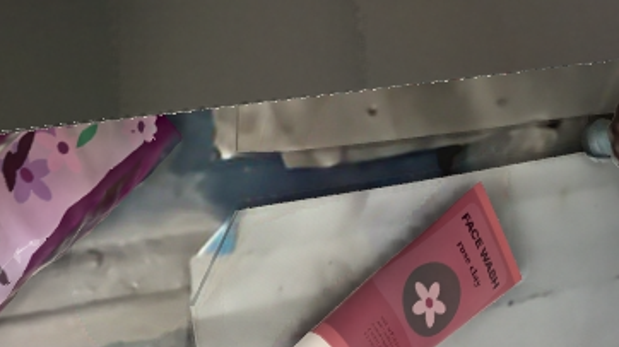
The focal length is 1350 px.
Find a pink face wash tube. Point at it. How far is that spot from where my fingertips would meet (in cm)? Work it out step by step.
Where the fingertips would meet: at (238, 222), depth ≈ 13.7 cm
Pink face wash tube: at (452, 269), depth ≈ 76.9 cm
Ahead = object depth − fingertip depth = 76.9 − 13.7 = 63.2 cm
Right of the fingertips ≈ 7.2 cm
Down from the fingertips ≈ 11.6 cm
Total distance = √(ahead² + right² + down²) = √(63.2² + 7.2² + 11.6²) = 64.7 cm
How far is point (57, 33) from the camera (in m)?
0.41
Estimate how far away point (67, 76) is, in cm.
40.7
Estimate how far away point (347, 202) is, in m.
0.77
